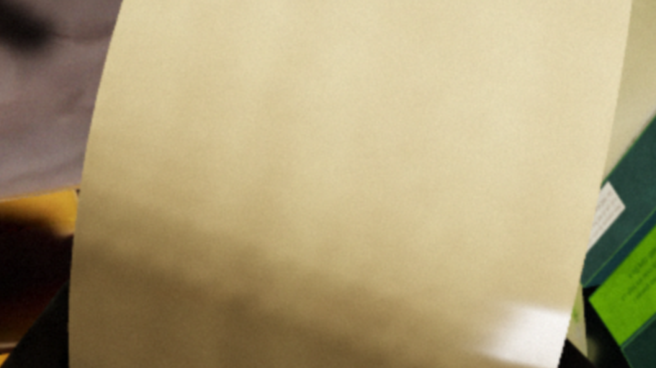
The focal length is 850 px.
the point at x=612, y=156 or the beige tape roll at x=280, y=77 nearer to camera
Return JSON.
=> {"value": "beige tape roll at x=280, y=77"}
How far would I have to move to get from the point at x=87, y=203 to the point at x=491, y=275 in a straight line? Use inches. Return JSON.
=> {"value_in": 1.5}
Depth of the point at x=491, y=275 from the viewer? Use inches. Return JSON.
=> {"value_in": 2.9}
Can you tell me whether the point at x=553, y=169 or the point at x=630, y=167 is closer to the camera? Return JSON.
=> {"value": "point at x=553, y=169"}
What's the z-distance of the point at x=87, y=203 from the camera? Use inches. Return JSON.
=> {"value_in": 3.1}
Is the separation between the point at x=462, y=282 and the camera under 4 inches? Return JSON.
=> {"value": true}
